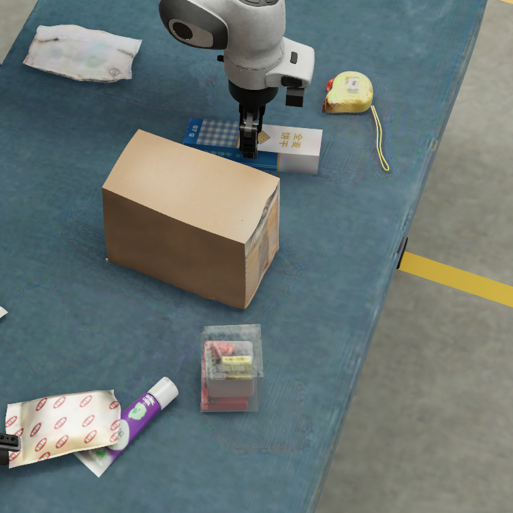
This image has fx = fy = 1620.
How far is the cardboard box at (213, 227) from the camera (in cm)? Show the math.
Real size ≈ 28.4 cm
Edges: (103, 185), (277, 251)
Apparent size = sqrt((277 - 103)^2 + (251 - 185)^2) = 186 px
Distance = focal length * real size / apparent size = 1620 * 28.4 / 186 = 247.4 cm
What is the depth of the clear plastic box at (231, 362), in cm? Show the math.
Real size ≈ 12.6 cm
Edges: (231, 325), (232, 411)
Apparent size = sqrt((232 - 231)^2 + (411 - 325)^2) = 86 px
Distance = focal length * real size / apparent size = 1620 * 12.6 / 86 = 237.3 cm
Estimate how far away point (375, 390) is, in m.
3.172
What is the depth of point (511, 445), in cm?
311.6
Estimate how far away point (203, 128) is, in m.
2.508
